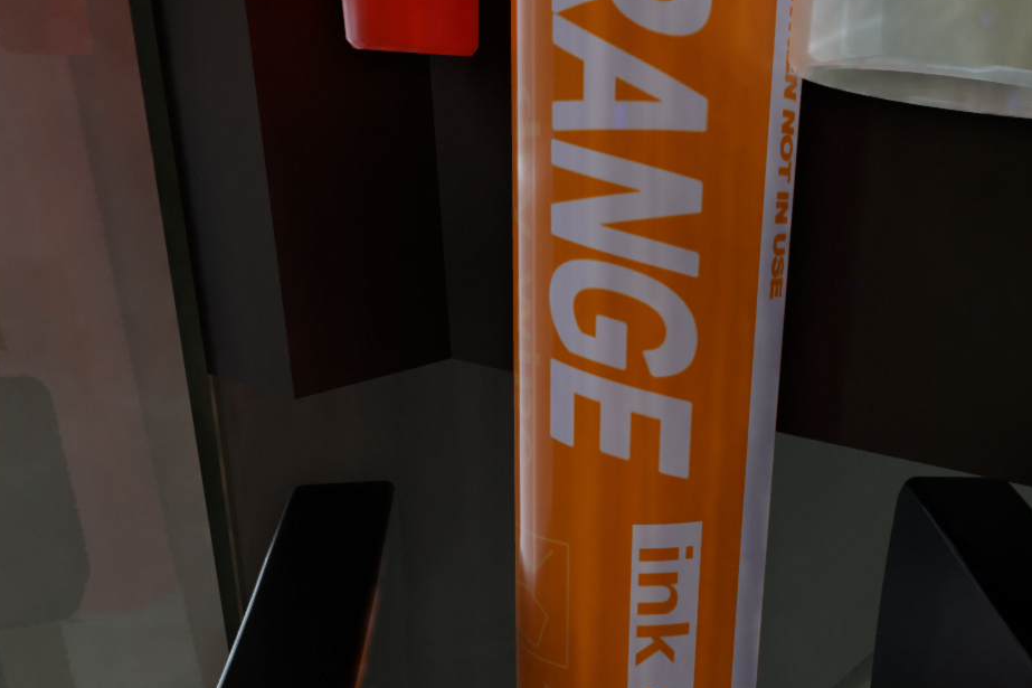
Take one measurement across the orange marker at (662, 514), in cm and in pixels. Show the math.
True span ≈ 1.6 cm
Edge pixels: (515, 515), (769, 514)
Apparent span = √((769 - 515)² + (515 - 514)²) = 254 px
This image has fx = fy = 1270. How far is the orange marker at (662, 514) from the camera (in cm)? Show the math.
Distance from the camera = focal length × true span / apparent span = 1270 × 1.6 / 254 = 8.0 cm
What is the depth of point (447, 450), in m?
0.129
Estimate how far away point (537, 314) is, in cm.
7.2
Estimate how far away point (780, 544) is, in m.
0.191
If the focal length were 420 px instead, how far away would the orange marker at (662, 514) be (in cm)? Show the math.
Distance from the camera = focal length × true span / apparent span = 420 × 1.6 / 254 = 2.6 cm
